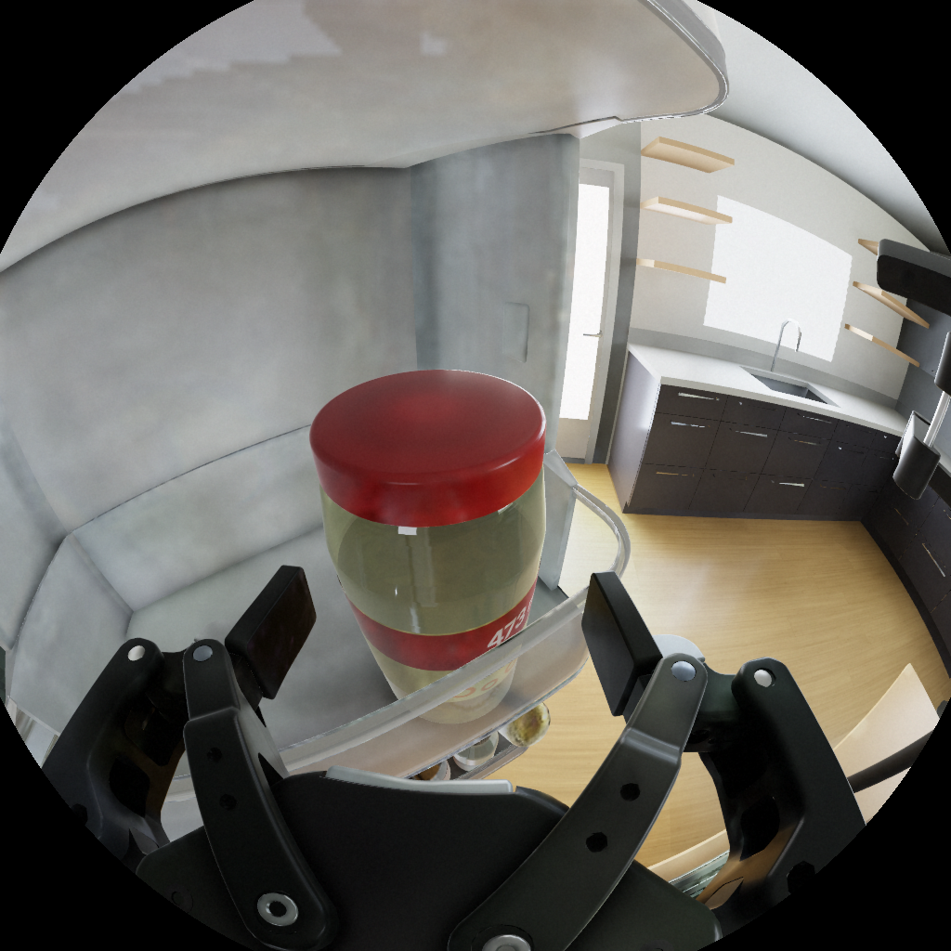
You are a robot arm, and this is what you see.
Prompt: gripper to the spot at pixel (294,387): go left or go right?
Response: left

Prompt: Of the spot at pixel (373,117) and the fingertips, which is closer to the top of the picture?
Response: the spot at pixel (373,117)

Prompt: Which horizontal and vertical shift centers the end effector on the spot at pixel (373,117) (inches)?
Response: left by 1.3 inches, up by 6.9 inches

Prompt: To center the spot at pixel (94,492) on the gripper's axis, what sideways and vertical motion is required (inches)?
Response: left by 9.5 inches, up by 0.4 inches

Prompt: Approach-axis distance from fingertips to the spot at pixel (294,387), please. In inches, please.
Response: approx. 5.0 inches

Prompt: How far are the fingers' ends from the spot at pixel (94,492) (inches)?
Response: approx. 9.6 inches

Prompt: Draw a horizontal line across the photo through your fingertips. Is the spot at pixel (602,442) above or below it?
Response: above

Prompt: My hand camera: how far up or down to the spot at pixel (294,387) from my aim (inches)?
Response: up by 2.0 inches

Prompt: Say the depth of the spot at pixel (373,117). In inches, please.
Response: approx. 3.6 inches

